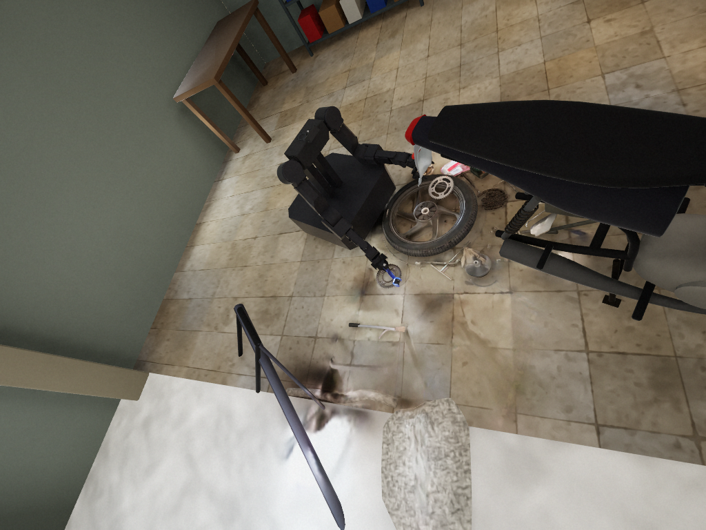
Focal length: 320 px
- depth from camera for pixel 594,250
- 48.1 in
- Camera distance of the motorcycle wheel near 439,245?
- 72.4 in
- Distance of pixel 500,115 from the lens?
- 42.3 in
- Report the depth value at pixel 652,279.
- 45.3 in
- When you look at this photo, can you tell me which of the two, pixel 358,158 or pixel 659,241, is positioned farther away from the camera that took it?
- Pixel 358,158
